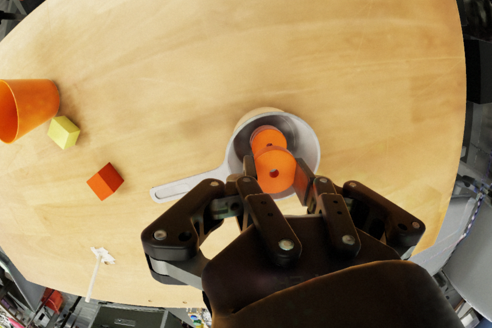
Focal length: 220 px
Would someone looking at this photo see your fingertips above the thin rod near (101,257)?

Yes

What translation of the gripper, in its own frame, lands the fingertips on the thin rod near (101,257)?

Left: 0.263 metres, down: 0.226 metres, forward: 0.073 metres

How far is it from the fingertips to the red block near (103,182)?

~0.199 metres

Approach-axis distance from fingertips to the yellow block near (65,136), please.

~0.054 metres

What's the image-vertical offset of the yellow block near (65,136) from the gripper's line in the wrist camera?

Up: 0.009 metres

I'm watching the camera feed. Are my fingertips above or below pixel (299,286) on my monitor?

Above

